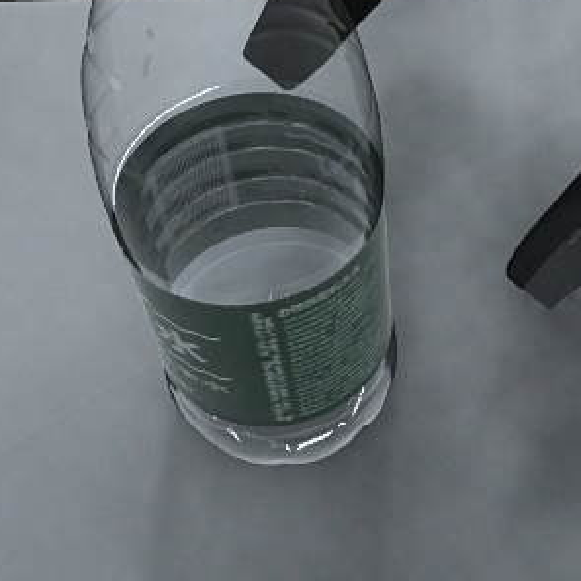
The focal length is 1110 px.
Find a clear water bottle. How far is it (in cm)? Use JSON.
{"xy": [231, 92], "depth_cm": 18.8}
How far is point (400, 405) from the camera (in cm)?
29.4
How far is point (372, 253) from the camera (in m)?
0.24
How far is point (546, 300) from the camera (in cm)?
24.7
